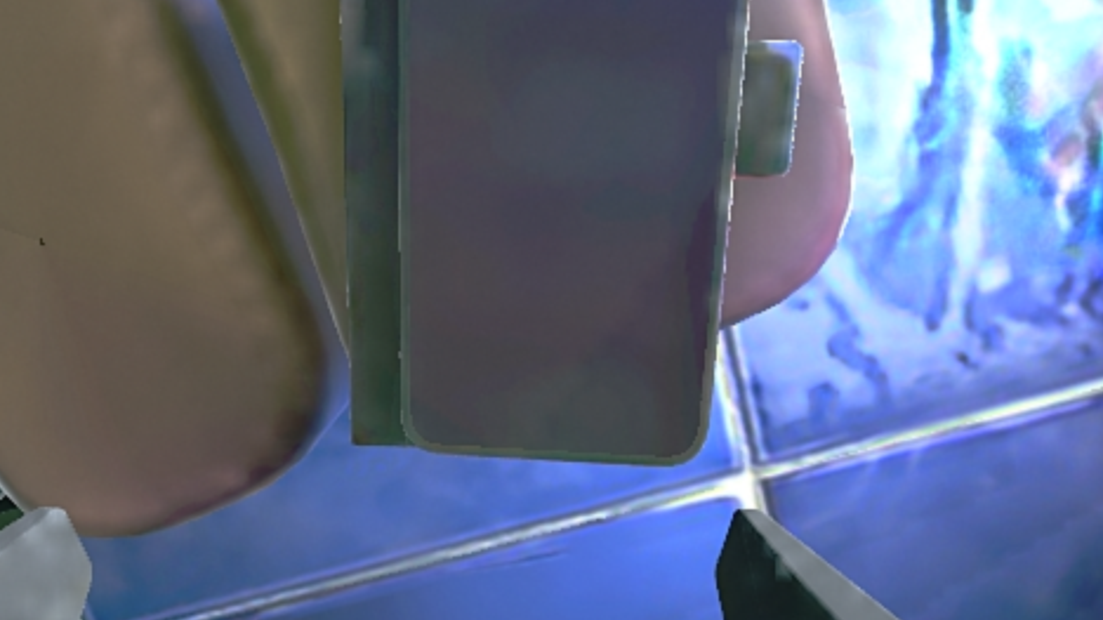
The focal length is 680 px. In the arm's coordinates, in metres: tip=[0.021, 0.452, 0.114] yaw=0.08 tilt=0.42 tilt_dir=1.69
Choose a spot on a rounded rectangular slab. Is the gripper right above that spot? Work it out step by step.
Rounded rectangular slab: at (569, 109)
Where the gripper would land: (432, 400)
Gap right in the image ≈ 0.030 m
Gap up in the image ≈ 0.065 m
Image right, in the arm's axes = (cos(yaw), sin(yaw)) = (cos(0.08), sin(0.08)) = (0.997, 0.080)
Image up, in the arm's axes = (-sin(yaw), cos(yaw)) = (-0.080, 0.997)
Move = gap right · image right + gap up · image up = 0.030 · (0.997, 0.080) + 0.065 · (-0.080, 0.997) = (0.025, 0.067) m
New position = tip + move = (0.021, 0.452) + (0.025, 0.067) = (0.046, 0.519) m
Length of the move = √(0.025² + 0.067²) = 0.072 m
Lined up (within 0.02 m)? 0.072 ≥ 0.02, so no
